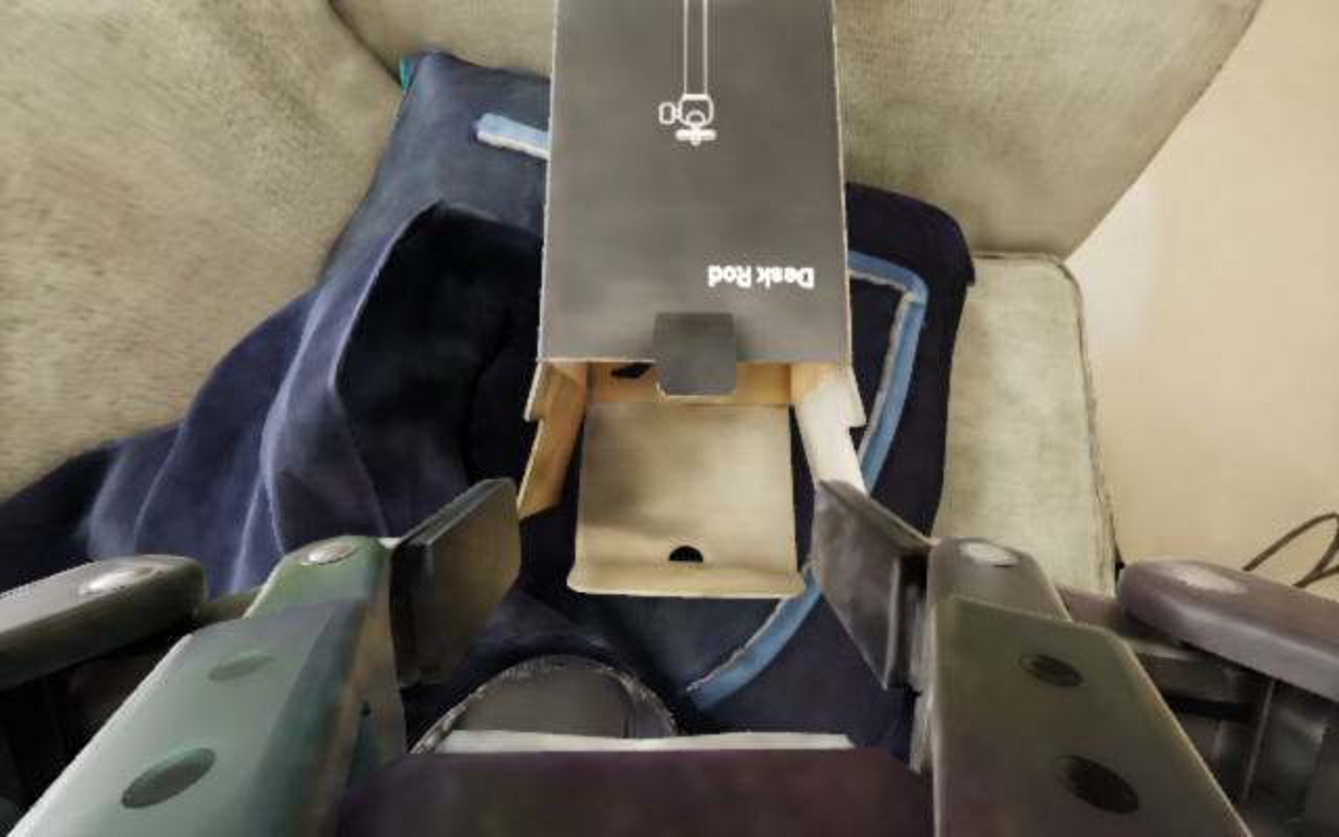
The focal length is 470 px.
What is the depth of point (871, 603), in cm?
7.3
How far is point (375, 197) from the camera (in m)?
0.26
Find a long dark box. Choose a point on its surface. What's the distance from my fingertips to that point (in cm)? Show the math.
Where the fingertips would meet: at (662, 517), depth ~ 10.8 cm
Long dark box: at (714, 149), depth ~ 13.9 cm
Ahead = object depth - fingertip depth = 13.9 - 10.8 = 3.1 cm
Right of the fingertips ~ 1.5 cm
Down from the fingertips ~ -10.1 cm
Total distance = sqrt(ahead**2 + right**2 + down**2) = sqrt(3.1**2 + 1.5**2 + (-10.1)**2) = 10.7 cm
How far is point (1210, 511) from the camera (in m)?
0.80
